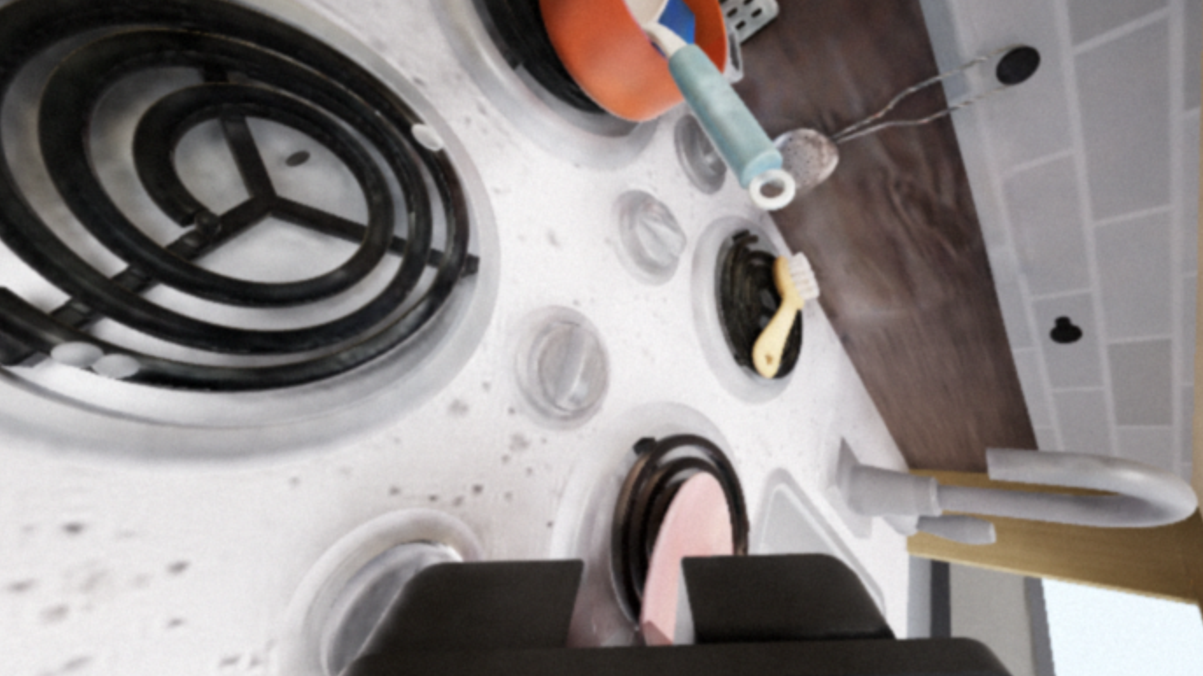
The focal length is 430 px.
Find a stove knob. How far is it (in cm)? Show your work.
Pixel: (573, 361)
Endpoints: (567, 323), (567, 414)
Apparent span = 414 - 323 = 91 px
Real span ≈ 3.7 cm
Depth = focal length × real span / apparent span = 430 × 3.7 / 91 = 17.5 cm
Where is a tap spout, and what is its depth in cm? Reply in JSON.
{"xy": [1142, 494], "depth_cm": 22.1}
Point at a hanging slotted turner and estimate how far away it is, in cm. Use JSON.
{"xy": [762, 2], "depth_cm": 25.0}
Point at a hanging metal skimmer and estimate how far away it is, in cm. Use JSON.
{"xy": [822, 165], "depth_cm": 30.7}
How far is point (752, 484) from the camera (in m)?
0.281
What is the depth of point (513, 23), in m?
0.172
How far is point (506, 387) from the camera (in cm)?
16.4
